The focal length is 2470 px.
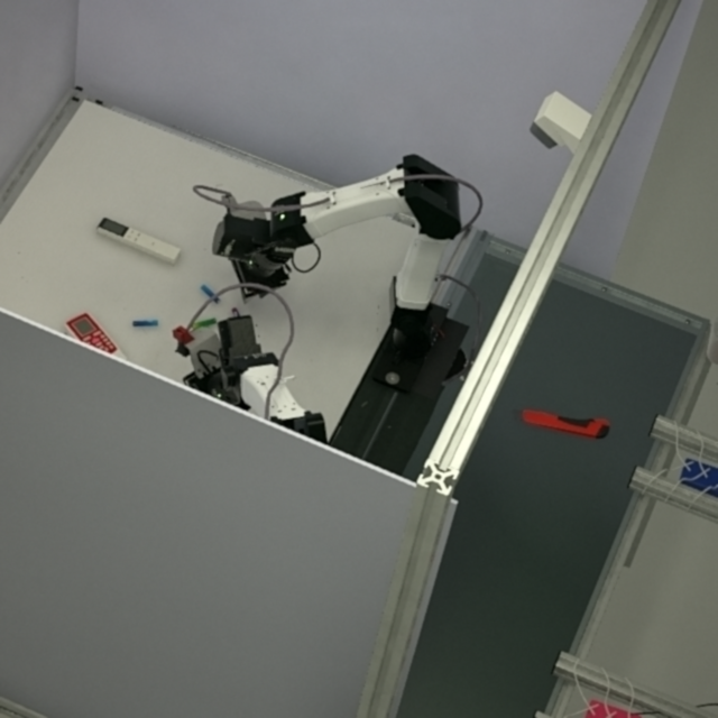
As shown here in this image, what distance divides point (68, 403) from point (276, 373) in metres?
0.640

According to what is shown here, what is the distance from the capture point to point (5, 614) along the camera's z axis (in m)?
3.648

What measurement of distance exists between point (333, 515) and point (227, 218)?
1030 mm

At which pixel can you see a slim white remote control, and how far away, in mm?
(171,251), 4349 mm

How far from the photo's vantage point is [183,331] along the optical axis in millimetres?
3942

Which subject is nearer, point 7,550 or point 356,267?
point 7,550

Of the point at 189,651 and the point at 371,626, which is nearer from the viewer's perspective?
the point at 371,626

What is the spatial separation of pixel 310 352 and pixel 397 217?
1.219 ft

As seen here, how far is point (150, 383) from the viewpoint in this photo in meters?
3.078

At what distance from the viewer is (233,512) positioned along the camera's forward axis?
126.46 inches

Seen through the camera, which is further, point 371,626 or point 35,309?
point 35,309

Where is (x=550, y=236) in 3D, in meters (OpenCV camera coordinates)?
(0.248, -0.159, 3.203)

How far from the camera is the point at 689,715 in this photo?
12.809ft

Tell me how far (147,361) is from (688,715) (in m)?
1.092

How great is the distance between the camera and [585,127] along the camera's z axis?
10.870ft

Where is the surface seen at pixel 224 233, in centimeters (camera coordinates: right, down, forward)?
(-21.9, -20.4, 403.4)

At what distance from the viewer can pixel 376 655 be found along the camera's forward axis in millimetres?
3242

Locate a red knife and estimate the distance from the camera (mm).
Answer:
(551, 422), 4237 mm

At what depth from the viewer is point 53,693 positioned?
12.359ft
